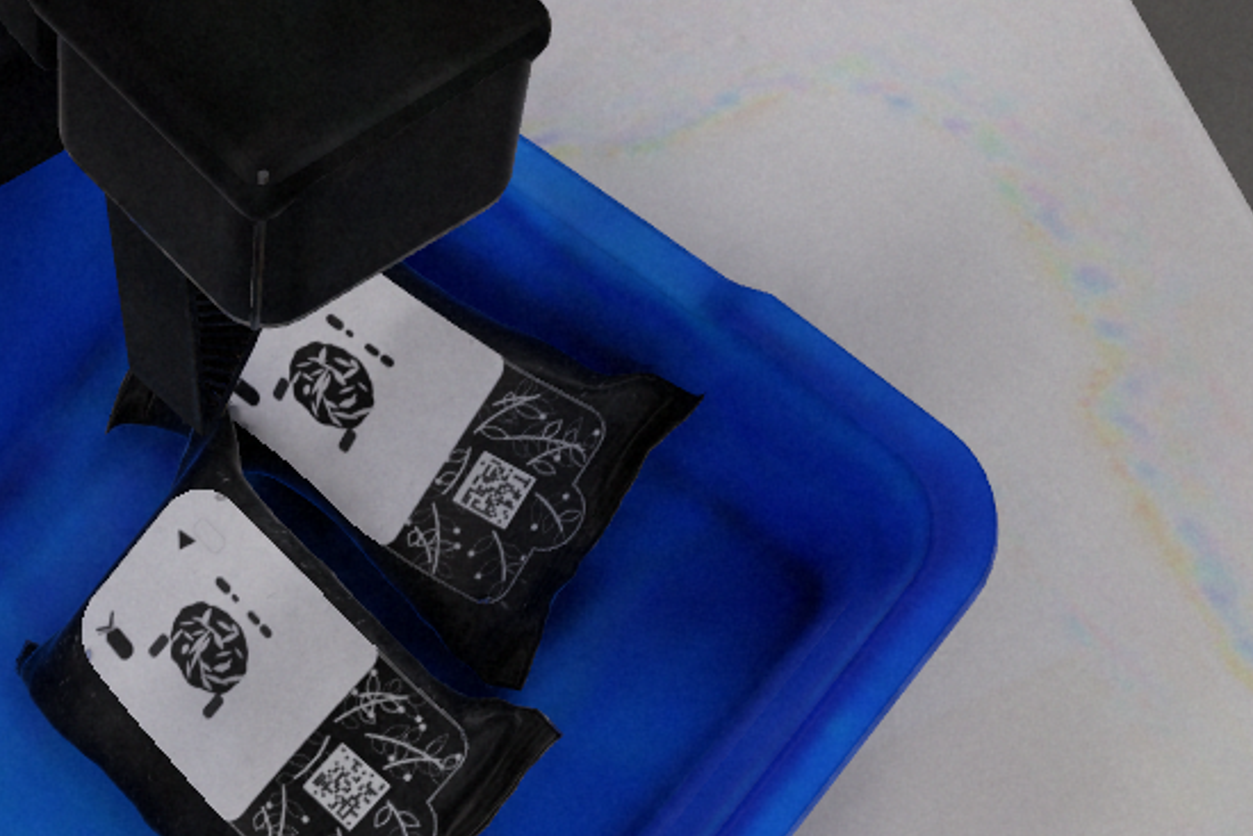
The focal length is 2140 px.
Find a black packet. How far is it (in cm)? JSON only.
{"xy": [231, 773], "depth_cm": 49.5}
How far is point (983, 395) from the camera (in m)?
0.53
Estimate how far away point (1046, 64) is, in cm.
54.4
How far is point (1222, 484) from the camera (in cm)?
52.1
